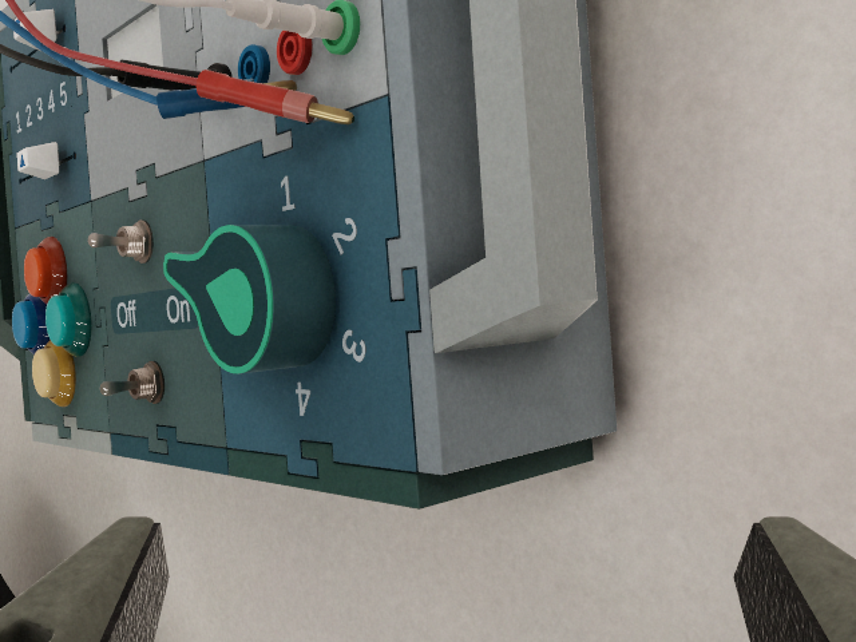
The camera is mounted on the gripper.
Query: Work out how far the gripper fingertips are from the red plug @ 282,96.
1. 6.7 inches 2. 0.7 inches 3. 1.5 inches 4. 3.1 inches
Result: 1. 6.7 inches
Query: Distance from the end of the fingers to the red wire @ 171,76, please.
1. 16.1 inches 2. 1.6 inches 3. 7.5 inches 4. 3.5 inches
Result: 3. 7.5 inches
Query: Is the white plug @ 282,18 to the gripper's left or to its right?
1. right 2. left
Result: 2. left
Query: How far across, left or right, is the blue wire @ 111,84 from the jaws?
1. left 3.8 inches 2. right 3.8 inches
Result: 1. left 3.8 inches
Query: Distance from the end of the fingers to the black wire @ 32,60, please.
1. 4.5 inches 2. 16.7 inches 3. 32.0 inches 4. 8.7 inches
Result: 4. 8.7 inches
